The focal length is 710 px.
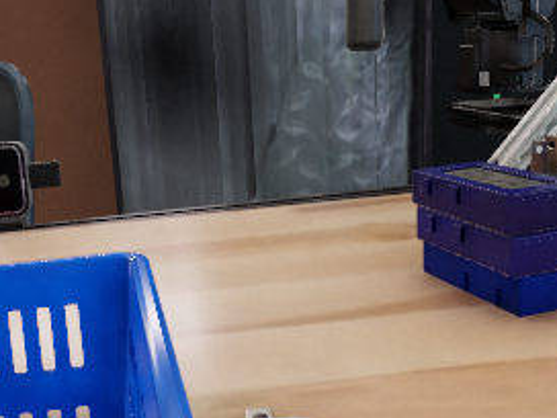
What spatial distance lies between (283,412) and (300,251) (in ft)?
0.518

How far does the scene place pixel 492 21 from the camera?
717 mm

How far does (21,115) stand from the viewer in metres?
1.344

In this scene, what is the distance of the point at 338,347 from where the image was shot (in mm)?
251

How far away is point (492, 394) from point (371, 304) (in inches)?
3.00

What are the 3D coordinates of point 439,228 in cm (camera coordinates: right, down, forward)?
(6.3, 0.8, 30.4)

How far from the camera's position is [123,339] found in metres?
0.168

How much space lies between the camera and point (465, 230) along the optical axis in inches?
11.34

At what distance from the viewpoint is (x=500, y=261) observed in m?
0.272

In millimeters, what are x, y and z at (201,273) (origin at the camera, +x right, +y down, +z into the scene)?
(-37, 30, 332)

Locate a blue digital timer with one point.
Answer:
[467,191]

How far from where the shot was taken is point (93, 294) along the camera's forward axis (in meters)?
0.167

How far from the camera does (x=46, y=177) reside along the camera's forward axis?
42.9cm
